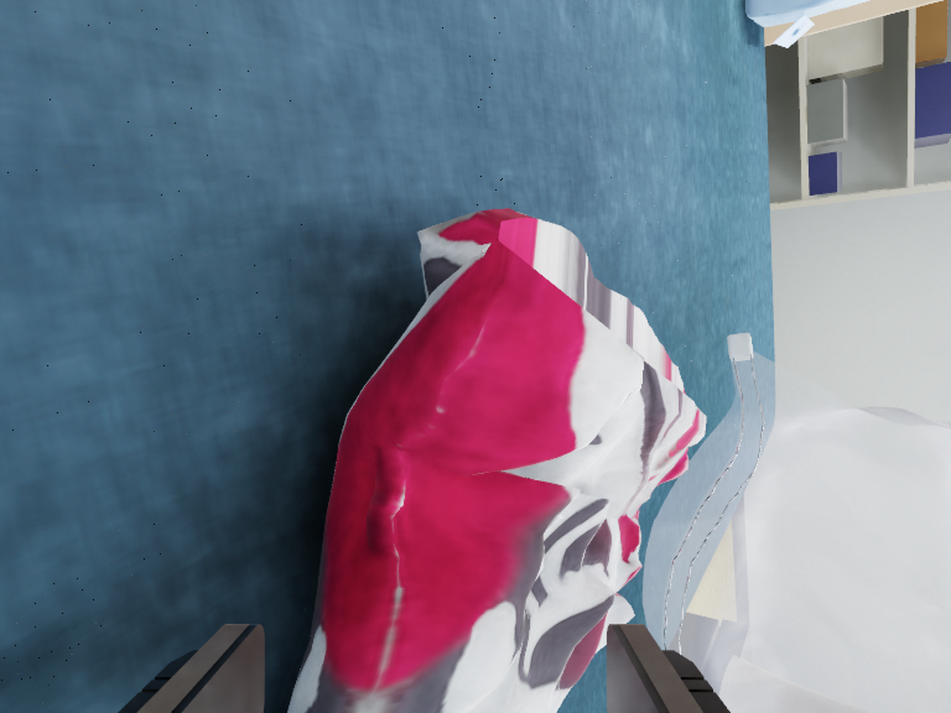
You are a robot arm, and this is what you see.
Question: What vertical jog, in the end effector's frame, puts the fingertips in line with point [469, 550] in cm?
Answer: Up 1.6 cm.

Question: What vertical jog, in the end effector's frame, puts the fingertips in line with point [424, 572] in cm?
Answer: Up 1.2 cm.

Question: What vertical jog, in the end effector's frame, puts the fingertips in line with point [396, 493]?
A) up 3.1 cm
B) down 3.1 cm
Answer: A)

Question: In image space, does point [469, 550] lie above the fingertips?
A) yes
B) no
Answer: A)

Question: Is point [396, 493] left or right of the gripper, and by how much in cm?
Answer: Left 1.1 cm.

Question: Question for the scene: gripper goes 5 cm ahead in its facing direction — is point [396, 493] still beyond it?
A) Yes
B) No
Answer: B)

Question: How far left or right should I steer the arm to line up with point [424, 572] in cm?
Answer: Left 0.4 cm.

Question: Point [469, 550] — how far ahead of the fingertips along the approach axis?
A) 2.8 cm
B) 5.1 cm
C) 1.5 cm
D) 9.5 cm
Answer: A)

